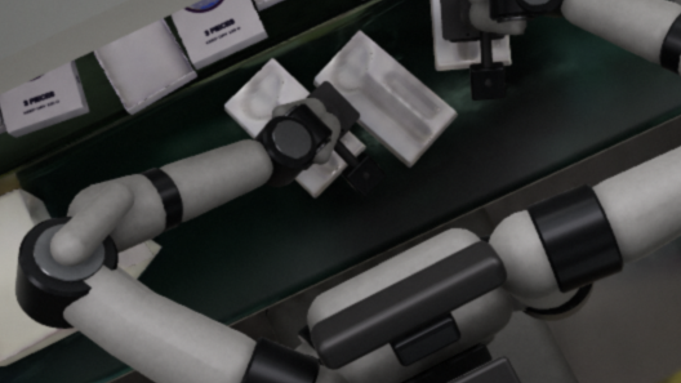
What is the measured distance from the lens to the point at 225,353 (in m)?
0.889

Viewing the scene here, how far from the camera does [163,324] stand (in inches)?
35.18

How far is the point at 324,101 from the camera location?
1220mm

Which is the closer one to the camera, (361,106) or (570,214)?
(570,214)

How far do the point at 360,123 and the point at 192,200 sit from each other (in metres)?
0.416

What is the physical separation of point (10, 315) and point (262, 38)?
496mm

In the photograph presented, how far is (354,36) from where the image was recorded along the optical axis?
138.2cm

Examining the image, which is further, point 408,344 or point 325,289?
point 325,289

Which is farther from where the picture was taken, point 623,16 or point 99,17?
point 623,16

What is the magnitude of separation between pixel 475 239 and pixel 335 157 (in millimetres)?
383

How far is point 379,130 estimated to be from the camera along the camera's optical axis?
1.355 metres

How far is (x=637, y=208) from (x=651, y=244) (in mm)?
38

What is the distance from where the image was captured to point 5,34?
487 millimetres

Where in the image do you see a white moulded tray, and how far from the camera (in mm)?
[419,121], 1363 mm

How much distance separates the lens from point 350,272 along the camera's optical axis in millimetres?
1901

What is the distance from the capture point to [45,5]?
488mm

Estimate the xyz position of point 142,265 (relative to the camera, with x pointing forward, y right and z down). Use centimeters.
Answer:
(136.8, -27.0, 10.0)

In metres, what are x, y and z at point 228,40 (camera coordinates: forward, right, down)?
(1.373, -0.153, -0.207)
